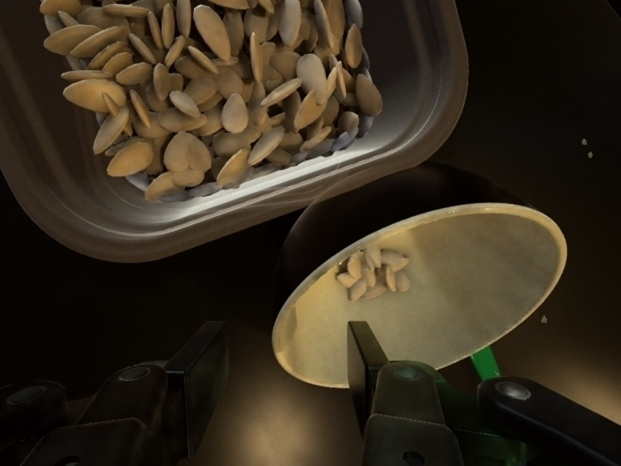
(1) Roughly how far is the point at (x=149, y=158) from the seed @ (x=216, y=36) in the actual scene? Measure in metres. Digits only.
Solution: 0.053
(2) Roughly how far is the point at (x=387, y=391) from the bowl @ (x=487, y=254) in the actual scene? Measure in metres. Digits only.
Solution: 0.110
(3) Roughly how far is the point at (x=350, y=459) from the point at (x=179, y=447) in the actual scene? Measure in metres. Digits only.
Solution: 0.168
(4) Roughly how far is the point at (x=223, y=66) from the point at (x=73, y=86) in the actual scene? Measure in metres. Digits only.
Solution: 0.051
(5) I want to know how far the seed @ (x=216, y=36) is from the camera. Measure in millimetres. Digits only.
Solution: 115
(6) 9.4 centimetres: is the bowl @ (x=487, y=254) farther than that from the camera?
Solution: yes
